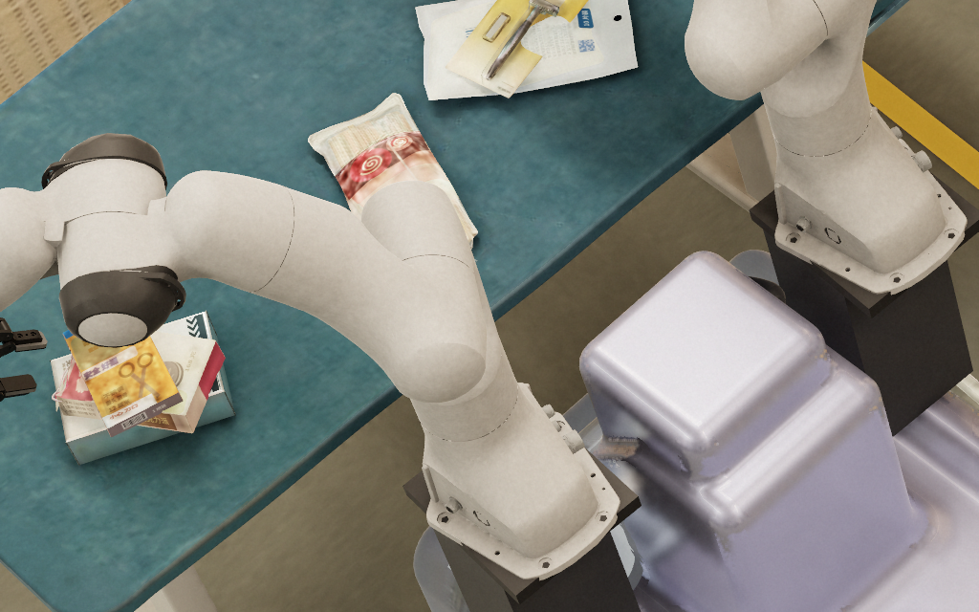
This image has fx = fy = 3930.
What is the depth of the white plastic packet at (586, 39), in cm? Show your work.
Real size ≈ 12.1 cm
Endpoints: (530, 51), (632, 31)
Size in the image = √((632 − 530)² + (51 − 31)²) = 104 px
Distance = focal length × real size ÷ size in the image = 3930 × 12.1 ÷ 104 = 457.2 cm
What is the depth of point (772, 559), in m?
4.301
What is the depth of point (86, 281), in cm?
379.8
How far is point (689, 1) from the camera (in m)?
4.595
